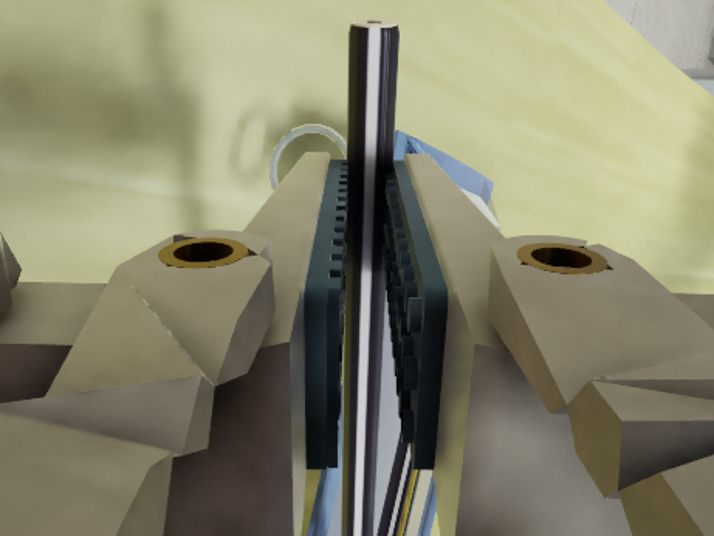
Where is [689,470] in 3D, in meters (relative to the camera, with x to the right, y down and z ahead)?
(0.012, 0.007, 0.022)

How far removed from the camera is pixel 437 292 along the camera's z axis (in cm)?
5.2

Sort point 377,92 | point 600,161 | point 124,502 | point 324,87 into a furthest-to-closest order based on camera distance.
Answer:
point 600,161
point 324,87
point 377,92
point 124,502

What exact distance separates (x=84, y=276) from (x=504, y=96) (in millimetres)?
181

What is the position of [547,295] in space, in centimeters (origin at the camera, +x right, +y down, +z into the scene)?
(1.1, 0.2, 3.7)

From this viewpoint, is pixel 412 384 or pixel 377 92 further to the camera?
pixel 377 92

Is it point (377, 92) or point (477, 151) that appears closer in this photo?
point (377, 92)

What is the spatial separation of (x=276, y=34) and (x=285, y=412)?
15.6 centimetres

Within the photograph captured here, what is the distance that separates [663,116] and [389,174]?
1.089 ft

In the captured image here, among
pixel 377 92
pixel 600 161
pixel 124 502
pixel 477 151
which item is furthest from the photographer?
pixel 600 161

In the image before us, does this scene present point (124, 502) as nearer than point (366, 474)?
Yes

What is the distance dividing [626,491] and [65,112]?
0.148m

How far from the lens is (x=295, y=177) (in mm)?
85

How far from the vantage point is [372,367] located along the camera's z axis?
0.117m

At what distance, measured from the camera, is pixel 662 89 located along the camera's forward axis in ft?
1.187

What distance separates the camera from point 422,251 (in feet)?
0.200

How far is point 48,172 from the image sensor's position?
14.2 centimetres

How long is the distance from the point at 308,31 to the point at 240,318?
0.167 m

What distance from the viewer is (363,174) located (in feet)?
0.324

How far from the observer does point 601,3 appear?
0.296 meters

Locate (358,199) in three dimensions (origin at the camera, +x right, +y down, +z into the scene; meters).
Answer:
(0.000, -0.011, 0.101)

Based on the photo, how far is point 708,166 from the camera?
42.6 centimetres

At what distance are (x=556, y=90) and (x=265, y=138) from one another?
163mm
